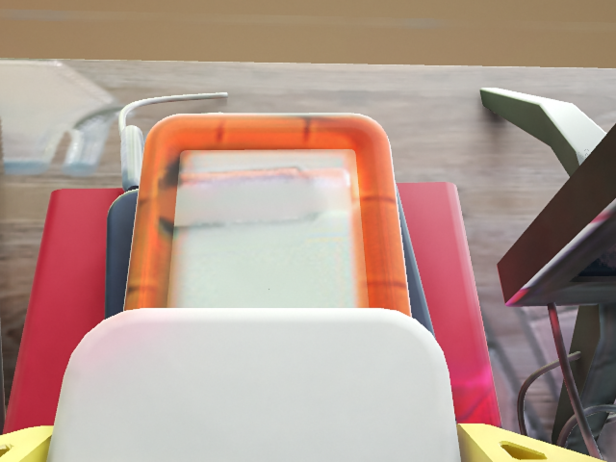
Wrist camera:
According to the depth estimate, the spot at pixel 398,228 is 16 cm from the camera.
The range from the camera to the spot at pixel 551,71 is 30 cm.
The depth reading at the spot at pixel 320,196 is 16 cm.
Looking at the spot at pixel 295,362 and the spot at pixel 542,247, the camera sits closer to the spot at pixel 295,362.
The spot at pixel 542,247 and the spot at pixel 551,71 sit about 19 cm from each other.
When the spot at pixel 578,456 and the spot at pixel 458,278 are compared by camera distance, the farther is the spot at pixel 458,278.
